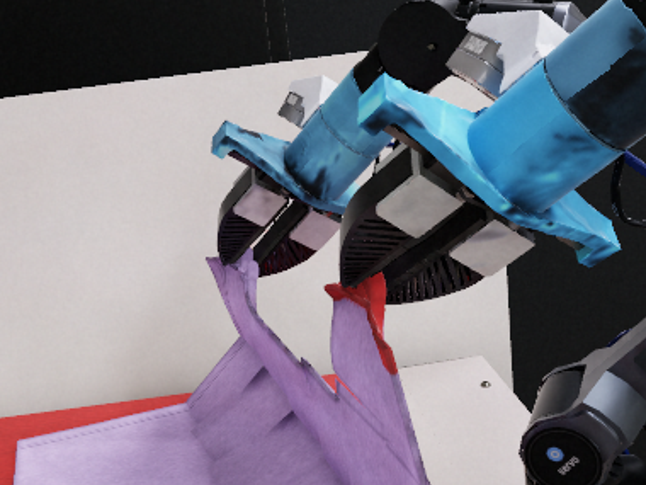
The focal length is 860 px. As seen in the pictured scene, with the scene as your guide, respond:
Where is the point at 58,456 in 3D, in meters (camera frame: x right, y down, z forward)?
(-0.226, 0.183, 0.731)

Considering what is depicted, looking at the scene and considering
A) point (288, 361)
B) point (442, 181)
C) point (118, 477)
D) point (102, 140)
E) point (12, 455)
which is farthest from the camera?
point (102, 140)

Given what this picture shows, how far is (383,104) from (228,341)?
2.286 ft

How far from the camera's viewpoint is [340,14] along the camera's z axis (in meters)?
1.57

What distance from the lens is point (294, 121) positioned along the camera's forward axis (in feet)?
2.33

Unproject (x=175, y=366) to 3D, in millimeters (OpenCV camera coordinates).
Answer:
(-181, 152, 1055)

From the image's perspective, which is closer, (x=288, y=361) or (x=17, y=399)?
(x=288, y=361)

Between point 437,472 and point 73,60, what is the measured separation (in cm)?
77.8

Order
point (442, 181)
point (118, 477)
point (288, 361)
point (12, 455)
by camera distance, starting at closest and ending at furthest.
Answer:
point (442, 181) < point (288, 361) < point (118, 477) < point (12, 455)

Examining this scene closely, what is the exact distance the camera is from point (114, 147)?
976mm

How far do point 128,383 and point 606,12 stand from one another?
80.9 centimetres

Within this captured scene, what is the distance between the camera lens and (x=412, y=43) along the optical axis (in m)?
0.59

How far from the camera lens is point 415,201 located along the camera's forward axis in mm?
437

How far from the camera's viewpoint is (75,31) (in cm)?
122.5

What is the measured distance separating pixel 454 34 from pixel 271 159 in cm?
16.9

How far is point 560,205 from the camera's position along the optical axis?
453 mm

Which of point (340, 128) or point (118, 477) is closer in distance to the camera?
point (340, 128)

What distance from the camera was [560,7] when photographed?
56.7cm

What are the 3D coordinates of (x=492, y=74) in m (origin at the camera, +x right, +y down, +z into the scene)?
(0.089, -0.089, 0.462)

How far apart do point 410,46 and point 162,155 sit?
467 mm

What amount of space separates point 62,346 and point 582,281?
1.13 meters

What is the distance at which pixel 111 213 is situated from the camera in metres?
0.99

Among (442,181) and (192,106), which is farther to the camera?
(192,106)
